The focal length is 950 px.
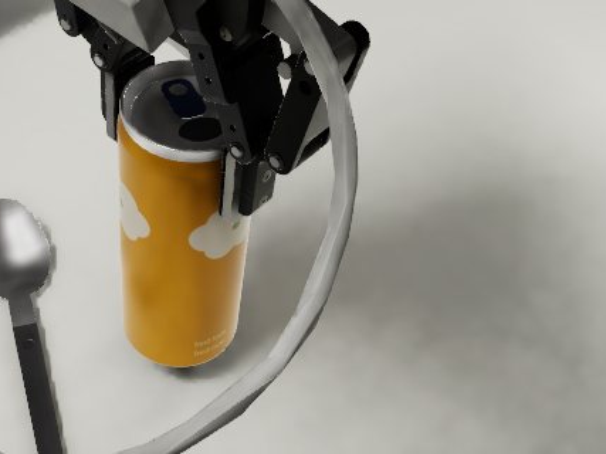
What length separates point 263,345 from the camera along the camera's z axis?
501 millimetres

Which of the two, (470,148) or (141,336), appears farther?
(470,148)

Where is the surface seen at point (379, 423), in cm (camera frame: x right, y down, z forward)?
(3.9, 10.0, 48.0)

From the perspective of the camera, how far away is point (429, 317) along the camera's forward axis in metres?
0.528

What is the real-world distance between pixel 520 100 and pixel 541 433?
26.1 cm

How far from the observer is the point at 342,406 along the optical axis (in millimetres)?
483

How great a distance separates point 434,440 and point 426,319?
0.074 metres

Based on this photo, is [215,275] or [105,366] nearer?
[215,275]

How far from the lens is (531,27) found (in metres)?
0.717

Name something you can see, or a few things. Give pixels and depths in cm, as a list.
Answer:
- black handled spoon (17,266): 51.0 cm

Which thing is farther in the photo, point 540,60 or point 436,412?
point 540,60

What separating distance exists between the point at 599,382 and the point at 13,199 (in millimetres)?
342

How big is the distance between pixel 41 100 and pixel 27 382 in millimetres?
208

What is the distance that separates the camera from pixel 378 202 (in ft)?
1.899

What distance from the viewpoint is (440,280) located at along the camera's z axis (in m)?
0.546

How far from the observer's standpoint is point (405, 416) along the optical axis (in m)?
0.485

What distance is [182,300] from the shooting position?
0.421 m

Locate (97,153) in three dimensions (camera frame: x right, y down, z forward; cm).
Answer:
(-12.4, -4.4, 57.3)
